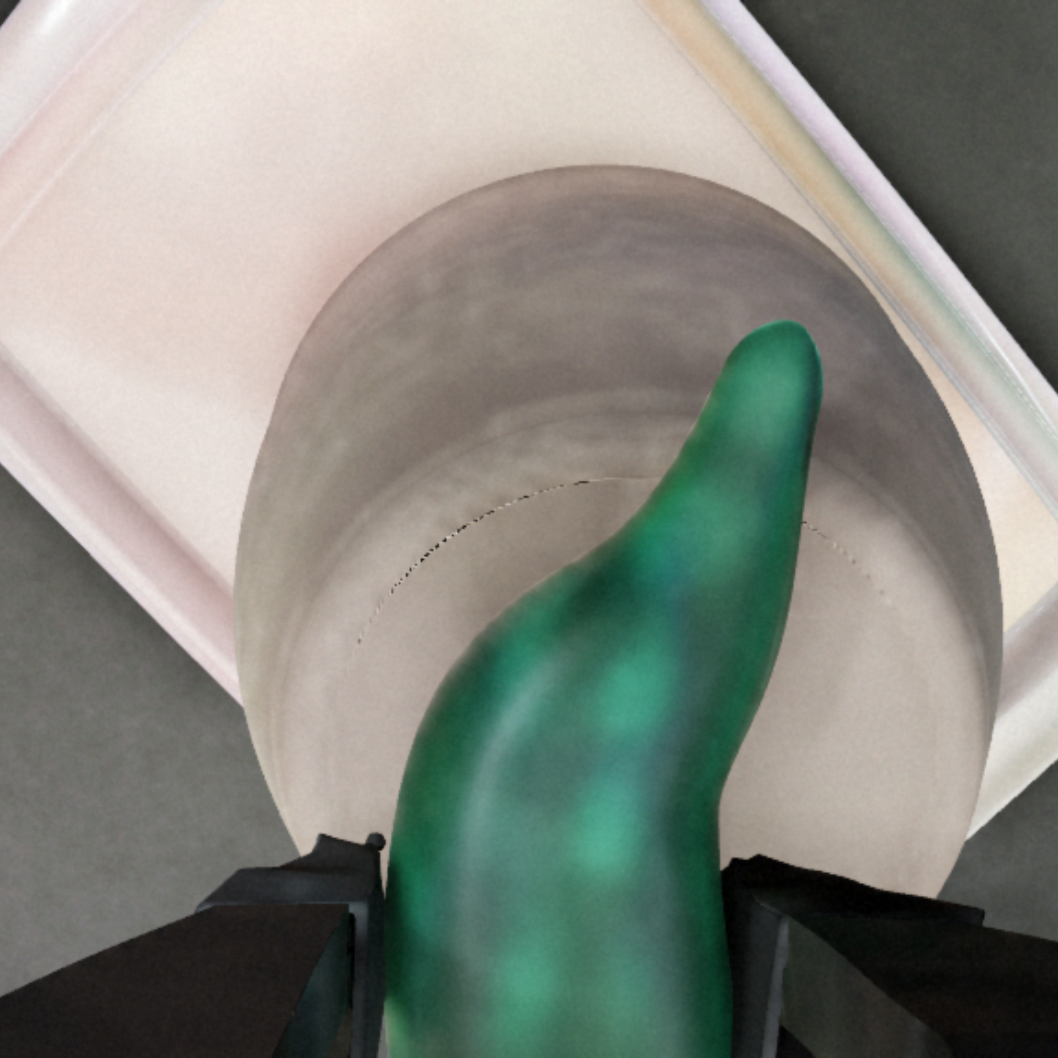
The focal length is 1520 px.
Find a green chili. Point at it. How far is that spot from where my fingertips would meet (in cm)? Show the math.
Where the fingertips would meet: pixel (549, 885), depth ≈ 15.6 cm
Green chili: pixel (618, 904), depth ≈ 13.3 cm
Forward = object depth - fingertip depth = 13.3 - 15.6 = -2.3 cm
Right of the fingertips ≈ 0.6 cm
Down from the fingertips ≈ -0.4 cm
Straight-line distance = √(forward² + right² + down²) = √((-2.3)² + 0.6² + (-0.4)²) = 2.4 cm
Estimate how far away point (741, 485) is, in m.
0.136
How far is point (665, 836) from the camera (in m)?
0.133
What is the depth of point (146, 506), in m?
0.286
